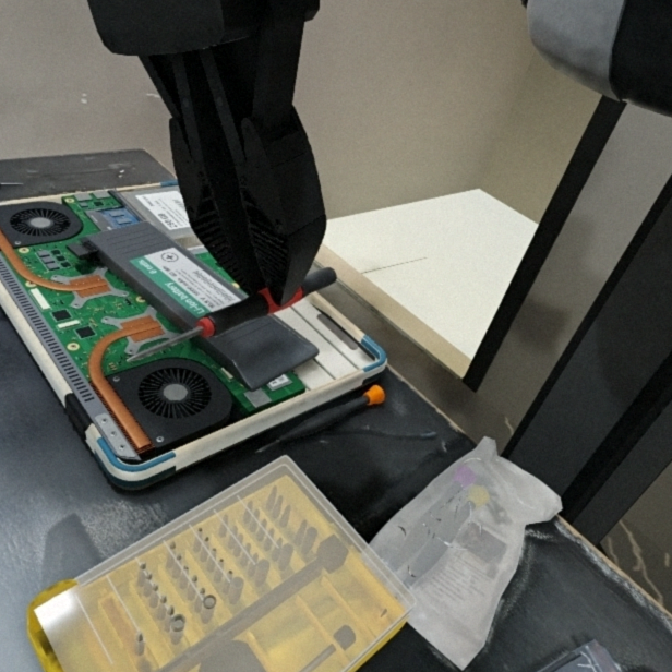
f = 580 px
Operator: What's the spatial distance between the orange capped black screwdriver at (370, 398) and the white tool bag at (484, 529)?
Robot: Close to 5.0 in.
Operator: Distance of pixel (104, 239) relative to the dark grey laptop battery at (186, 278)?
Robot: ~3.2 in
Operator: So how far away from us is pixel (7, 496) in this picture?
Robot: 13.0 in or so.
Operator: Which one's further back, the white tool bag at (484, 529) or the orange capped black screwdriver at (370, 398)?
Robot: That would be the orange capped black screwdriver.
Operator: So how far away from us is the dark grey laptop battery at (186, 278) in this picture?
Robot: Depth: 18.5 in.
